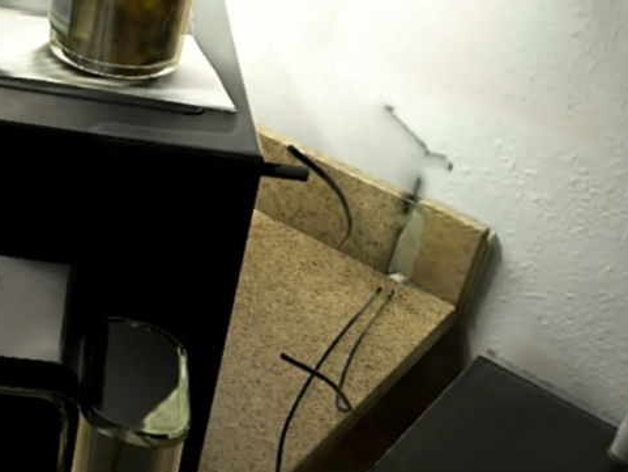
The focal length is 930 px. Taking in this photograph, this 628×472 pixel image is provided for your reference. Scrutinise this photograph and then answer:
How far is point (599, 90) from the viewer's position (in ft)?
2.963

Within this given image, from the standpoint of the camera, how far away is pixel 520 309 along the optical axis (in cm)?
102.1

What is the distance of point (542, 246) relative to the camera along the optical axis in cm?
98.4

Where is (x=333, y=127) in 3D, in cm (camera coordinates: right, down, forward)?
(2.1, -12.3, 106.3)

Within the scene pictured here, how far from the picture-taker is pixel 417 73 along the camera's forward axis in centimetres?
99.0

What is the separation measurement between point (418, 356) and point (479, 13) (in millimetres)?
353

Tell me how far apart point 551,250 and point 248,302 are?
1.041 ft

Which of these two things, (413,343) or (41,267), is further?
(413,343)

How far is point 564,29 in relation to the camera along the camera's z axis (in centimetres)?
90.0

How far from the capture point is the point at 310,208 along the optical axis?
3.585ft

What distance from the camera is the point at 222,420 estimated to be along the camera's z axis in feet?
2.613

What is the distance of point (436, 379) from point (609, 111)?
1.230ft

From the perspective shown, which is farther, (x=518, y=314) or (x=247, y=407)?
(x=518, y=314)

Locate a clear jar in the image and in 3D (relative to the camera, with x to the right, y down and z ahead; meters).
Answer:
(140, 12), at (-0.112, -0.144, 0.594)

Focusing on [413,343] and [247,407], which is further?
[413,343]

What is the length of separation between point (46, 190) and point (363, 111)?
53.6 centimetres

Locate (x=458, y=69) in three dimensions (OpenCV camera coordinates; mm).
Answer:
(147, -169, 966)

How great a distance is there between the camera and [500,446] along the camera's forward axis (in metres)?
0.889
